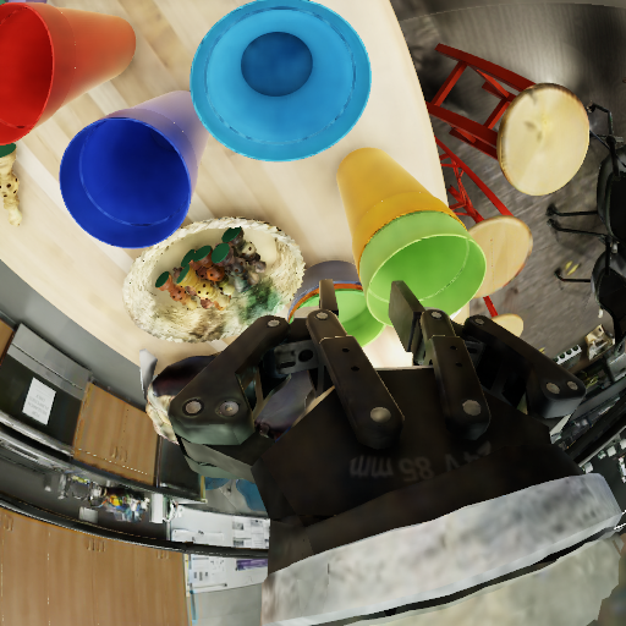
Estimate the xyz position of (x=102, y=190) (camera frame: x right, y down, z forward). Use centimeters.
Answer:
(-15.2, -8.8, 17.9)

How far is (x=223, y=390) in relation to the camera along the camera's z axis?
0.082 metres

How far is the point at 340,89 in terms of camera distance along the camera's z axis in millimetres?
158

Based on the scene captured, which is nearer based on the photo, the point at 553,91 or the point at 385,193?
the point at 385,193

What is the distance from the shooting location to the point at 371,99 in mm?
250

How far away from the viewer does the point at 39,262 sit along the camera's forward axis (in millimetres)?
328

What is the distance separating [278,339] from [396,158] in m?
0.279

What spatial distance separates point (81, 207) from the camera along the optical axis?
16.0cm

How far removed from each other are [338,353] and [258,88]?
0.262 metres

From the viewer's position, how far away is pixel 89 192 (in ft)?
0.545

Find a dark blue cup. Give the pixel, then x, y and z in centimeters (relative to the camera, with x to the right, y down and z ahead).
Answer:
(114, 160), at (-15.5, -11.9, 19.1)

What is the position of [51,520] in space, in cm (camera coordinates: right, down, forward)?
(-10.8, 8.5, 7.7)

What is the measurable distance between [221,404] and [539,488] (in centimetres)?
7.2

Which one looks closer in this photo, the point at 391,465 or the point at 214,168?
the point at 391,465

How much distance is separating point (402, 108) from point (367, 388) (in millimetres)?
296

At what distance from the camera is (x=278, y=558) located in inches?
1.80

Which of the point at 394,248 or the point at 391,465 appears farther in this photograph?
the point at 394,248

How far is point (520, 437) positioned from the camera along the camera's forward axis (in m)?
0.067
